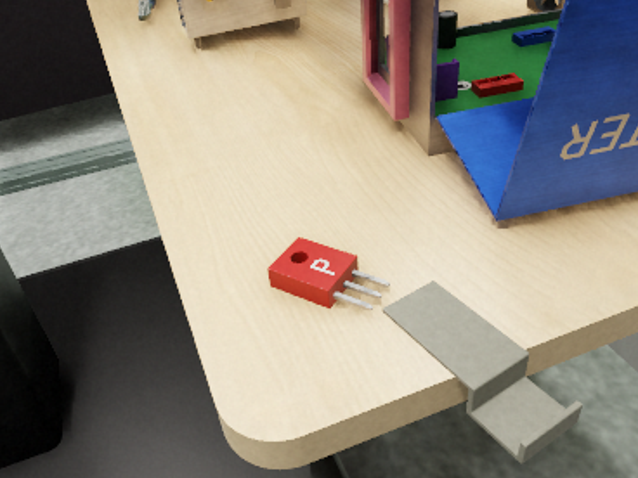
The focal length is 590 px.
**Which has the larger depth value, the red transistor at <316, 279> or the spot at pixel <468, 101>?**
spot at pixel <468, 101>

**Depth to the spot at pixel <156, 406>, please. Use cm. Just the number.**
67.8

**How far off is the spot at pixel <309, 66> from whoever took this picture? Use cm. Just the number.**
47.4

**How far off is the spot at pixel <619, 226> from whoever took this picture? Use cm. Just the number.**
28.7

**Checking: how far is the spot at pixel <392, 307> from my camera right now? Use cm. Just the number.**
25.1

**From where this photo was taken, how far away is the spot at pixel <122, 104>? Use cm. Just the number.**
44.7

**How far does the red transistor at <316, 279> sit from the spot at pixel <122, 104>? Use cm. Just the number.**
27.2

